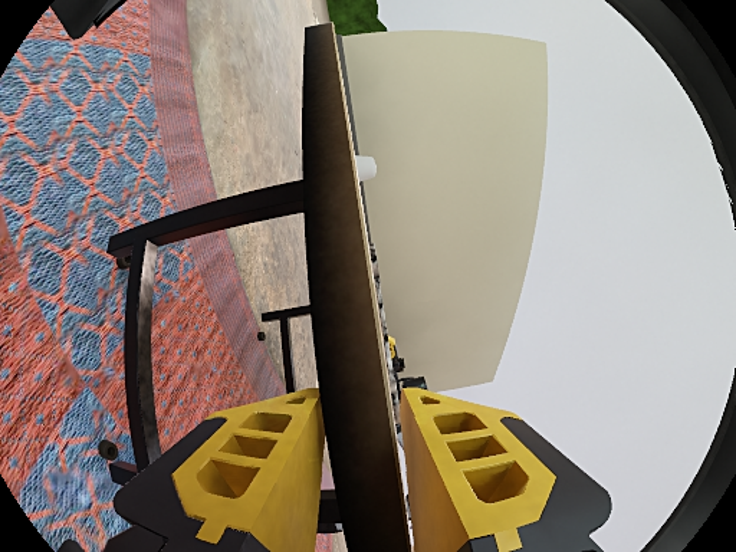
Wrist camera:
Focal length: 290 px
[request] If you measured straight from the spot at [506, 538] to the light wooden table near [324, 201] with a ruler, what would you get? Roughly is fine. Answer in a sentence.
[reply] The straight-line distance between the spot at [506, 538] and the light wooden table near [324, 201] is 10 cm.
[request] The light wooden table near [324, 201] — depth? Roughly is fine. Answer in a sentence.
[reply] From the viewpoint of this photo, the light wooden table near [324, 201] is 9 cm away.
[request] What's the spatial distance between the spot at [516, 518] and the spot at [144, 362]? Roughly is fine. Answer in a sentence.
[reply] Measured in 3D, the distance from the spot at [516, 518] to the spot at [144, 362] is 28 cm.
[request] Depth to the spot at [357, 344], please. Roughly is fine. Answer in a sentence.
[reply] Seen from the camera, the spot at [357, 344] lies at a depth of 8 cm.
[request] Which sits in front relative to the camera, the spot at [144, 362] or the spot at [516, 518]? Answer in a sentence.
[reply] Measured from the camera, the closer of the spot at [144, 362] and the spot at [516, 518] is the spot at [516, 518].
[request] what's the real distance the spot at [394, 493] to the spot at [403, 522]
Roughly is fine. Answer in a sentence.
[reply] The direct distance between the spot at [394, 493] and the spot at [403, 522] works out to 1 cm.
